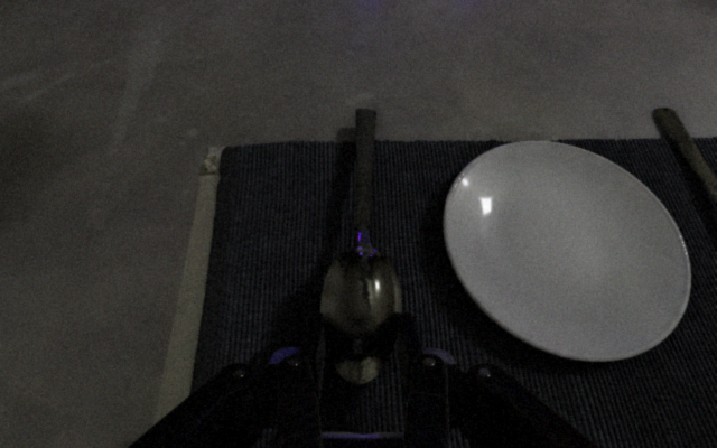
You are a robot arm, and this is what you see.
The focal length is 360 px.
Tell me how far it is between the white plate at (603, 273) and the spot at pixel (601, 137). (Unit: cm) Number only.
11.5
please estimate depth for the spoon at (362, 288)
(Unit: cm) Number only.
16.7
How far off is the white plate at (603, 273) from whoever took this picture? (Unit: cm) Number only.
20.7
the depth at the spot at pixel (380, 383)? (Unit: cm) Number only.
18.4
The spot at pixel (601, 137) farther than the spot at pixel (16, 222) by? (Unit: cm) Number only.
3.7
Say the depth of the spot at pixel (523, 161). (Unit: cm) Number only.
23.6
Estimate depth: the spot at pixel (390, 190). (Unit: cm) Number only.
23.8
